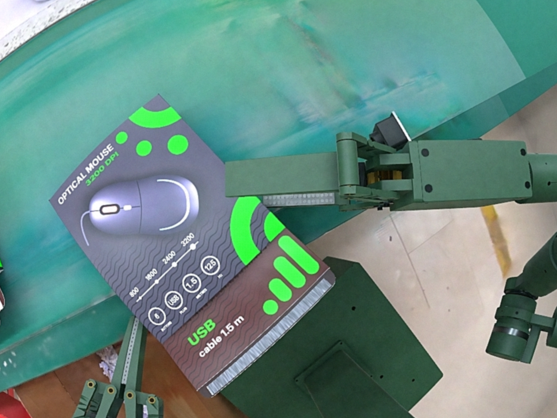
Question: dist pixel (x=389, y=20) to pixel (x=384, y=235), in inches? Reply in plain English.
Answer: About 36.2 inches, straight-line.

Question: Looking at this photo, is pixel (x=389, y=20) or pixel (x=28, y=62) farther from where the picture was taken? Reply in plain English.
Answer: Pixel (x=389, y=20) is further away.

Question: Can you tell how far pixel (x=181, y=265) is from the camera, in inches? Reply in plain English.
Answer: That's 9.8 inches.

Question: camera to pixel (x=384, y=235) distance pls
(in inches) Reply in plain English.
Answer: Somewhere near 46.2 inches.

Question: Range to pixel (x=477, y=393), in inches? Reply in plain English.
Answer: Estimated at 47.4 inches.

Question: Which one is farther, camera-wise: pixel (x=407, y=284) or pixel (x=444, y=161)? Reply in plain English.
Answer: The more distant is pixel (x=407, y=284).

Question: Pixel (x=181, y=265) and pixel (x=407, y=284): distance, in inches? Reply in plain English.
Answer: Roughly 45.5 inches.

